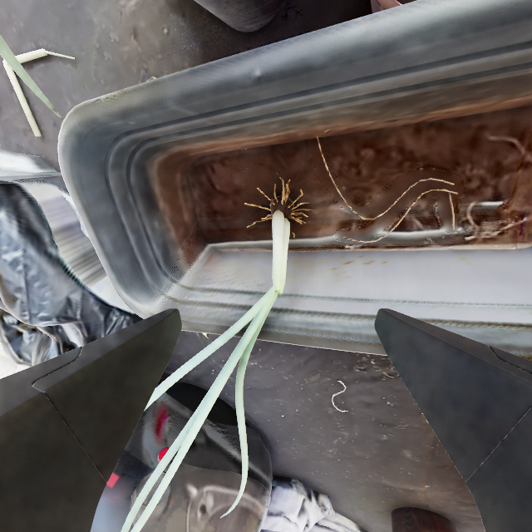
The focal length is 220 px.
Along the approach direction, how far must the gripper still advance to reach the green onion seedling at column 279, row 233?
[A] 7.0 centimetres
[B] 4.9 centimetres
A
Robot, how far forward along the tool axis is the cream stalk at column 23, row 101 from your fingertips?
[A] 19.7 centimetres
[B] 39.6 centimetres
A
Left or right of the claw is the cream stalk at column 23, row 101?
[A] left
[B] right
A
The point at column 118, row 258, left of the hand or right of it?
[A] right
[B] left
B
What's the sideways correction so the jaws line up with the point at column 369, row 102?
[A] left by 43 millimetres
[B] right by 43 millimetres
B
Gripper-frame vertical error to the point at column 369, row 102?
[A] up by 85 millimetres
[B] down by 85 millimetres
A
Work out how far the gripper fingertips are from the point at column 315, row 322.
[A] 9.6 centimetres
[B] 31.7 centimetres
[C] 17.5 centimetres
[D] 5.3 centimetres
D
